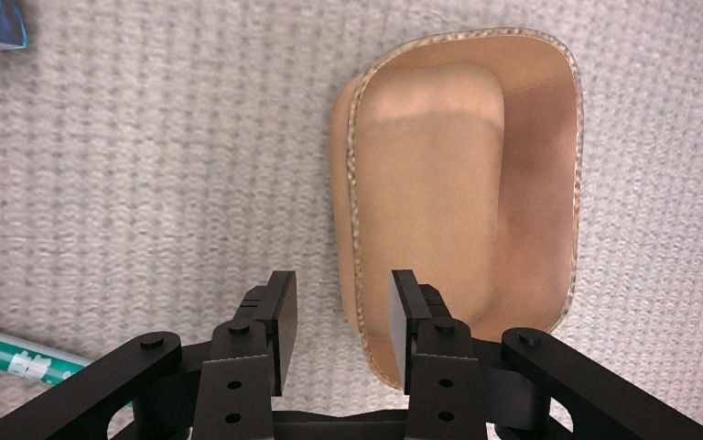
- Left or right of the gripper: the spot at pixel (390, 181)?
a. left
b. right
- b.
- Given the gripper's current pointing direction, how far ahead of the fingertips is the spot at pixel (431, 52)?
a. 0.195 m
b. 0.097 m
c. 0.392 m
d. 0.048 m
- b.
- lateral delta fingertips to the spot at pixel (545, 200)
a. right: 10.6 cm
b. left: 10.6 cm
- a.
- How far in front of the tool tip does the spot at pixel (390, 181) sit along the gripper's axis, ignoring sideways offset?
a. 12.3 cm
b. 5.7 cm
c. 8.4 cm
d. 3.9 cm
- a.
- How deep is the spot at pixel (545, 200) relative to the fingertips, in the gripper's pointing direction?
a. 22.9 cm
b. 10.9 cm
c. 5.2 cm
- b.
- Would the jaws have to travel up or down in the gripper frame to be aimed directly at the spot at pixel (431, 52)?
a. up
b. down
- a.
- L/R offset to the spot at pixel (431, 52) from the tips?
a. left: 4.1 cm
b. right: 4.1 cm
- b.
